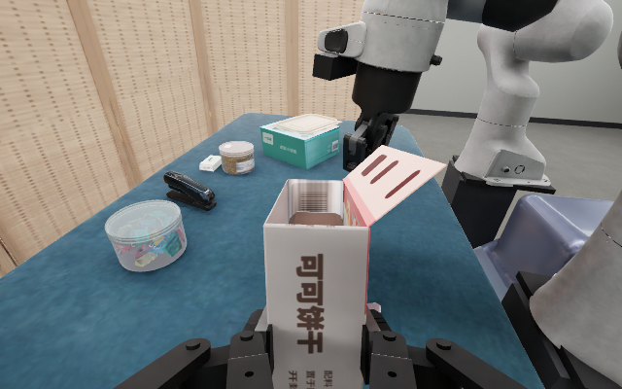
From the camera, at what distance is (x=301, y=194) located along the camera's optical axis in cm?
20.9

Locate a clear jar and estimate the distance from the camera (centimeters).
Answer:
[227, 163], 69.0 centimeters

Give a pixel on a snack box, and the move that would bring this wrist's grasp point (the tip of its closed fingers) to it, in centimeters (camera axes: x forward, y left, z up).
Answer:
(317,287), offset (-2.9, 0.0, 2.8)

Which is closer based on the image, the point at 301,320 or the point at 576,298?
the point at 301,320

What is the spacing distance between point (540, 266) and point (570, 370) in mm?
283

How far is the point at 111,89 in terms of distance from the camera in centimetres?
104.6

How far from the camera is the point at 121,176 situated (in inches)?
45.77

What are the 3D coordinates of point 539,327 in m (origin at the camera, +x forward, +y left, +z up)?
(0.352, -0.291, -0.169)

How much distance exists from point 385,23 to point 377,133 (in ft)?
0.393

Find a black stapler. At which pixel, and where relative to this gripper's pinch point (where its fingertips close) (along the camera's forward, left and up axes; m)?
(189, 188), offset (0.404, 0.245, 0.080)

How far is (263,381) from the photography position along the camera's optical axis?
0.074m

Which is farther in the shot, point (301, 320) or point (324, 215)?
point (324, 215)

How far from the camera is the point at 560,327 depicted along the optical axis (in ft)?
1.084

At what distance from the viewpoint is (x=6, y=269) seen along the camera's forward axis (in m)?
0.818

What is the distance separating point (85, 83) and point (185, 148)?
1.629 ft

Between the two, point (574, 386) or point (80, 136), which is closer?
point (574, 386)

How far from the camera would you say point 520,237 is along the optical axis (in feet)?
1.990

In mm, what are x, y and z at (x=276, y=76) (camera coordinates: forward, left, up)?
(1464, 183, 625)

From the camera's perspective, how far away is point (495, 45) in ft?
2.097

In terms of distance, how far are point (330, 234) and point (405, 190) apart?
1.37 inches
